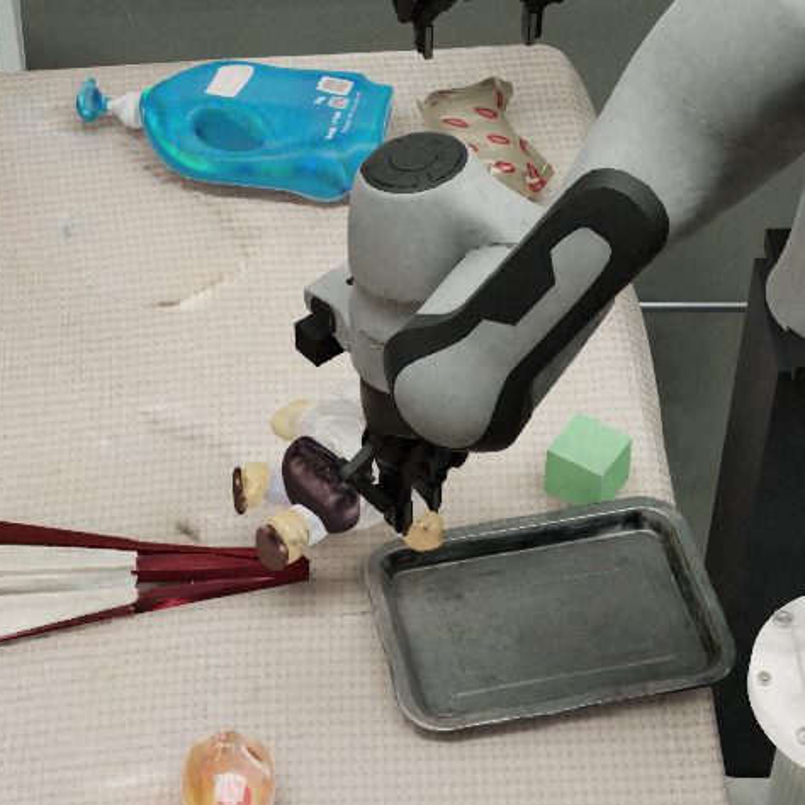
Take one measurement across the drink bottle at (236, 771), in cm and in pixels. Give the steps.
True span ≈ 6.5 cm
Edges: (182, 771), (275, 771)
Span in pixels = 275 − 182 = 93 px
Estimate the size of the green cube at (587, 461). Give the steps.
True span ≈ 6.8 cm
Edges: (569, 502), (605, 424)
Span in pixels = √((605 − 569)² + (502 − 424)²) = 86 px
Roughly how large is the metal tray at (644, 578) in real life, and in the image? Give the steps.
True span ≈ 25.8 cm
Edges: (380, 643), (711, 584)
Span in pixels = √((711 − 380)² + (643 − 584)²) = 336 px
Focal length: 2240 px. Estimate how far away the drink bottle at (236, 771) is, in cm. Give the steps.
Distance = focal length × true span ÷ span in pixels = 2240 × 6.5 ÷ 93 = 156.6 cm
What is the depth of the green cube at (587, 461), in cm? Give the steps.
Distance = focal length × true span ÷ span in pixels = 2240 × 6.8 ÷ 86 = 177.1 cm
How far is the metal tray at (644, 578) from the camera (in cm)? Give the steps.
Distance = focal length × true span ÷ span in pixels = 2240 × 25.8 ÷ 336 = 172.0 cm
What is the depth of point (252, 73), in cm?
207.0
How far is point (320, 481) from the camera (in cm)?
165.9
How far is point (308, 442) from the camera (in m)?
1.69
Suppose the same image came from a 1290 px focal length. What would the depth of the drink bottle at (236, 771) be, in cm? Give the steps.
Distance = focal length × true span ÷ span in pixels = 1290 × 6.5 ÷ 93 = 90.2 cm
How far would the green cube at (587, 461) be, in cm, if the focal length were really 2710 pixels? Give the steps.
Distance = focal length × true span ÷ span in pixels = 2710 × 6.8 ÷ 86 = 214.3 cm
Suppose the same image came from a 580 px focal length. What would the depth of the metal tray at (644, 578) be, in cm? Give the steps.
Distance = focal length × true span ÷ span in pixels = 580 × 25.8 ÷ 336 = 44.5 cm
